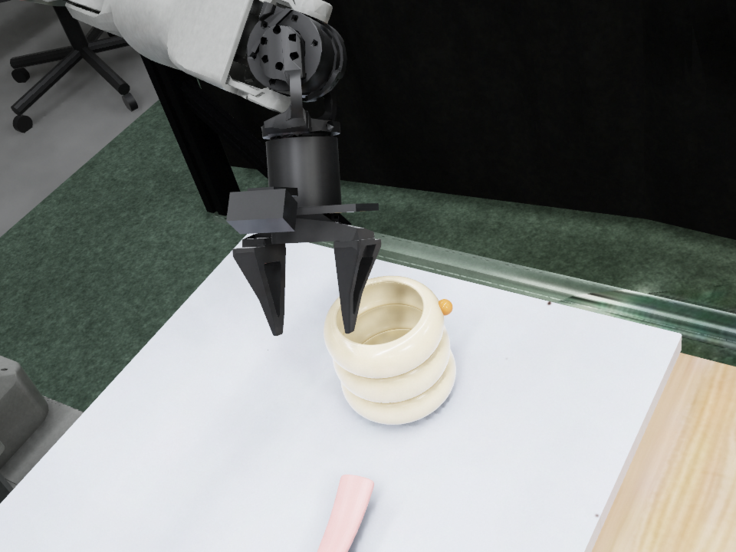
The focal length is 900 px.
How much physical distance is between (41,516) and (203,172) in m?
1.365

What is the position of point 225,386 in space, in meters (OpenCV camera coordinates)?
(-0.139, 0.107, 0.876)

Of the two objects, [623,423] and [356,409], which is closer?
[623,423]

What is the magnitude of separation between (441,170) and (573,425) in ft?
4.243

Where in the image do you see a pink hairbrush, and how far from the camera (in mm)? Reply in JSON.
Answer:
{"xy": [360, 492], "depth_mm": 720}

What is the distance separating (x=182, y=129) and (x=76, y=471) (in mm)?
1311

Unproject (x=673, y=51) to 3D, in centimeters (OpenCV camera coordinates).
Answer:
(51.7, -38.0, 153.3)

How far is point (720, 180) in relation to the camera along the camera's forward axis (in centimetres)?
167.5

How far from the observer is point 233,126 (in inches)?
77.87

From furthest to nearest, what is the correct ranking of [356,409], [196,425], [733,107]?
[733,107] → [196,425] → [356,409]

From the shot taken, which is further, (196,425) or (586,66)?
(586,66)

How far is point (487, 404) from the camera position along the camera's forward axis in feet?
2.595

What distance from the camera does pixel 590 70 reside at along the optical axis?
5.364 ft

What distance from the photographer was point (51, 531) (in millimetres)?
791

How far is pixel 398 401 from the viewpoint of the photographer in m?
0.768

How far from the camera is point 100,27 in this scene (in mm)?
978

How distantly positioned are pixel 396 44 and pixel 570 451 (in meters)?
1.227

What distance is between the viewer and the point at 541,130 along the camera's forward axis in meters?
1.806

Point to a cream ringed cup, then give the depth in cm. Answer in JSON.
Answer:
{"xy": [400, 356], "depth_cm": 73.3}
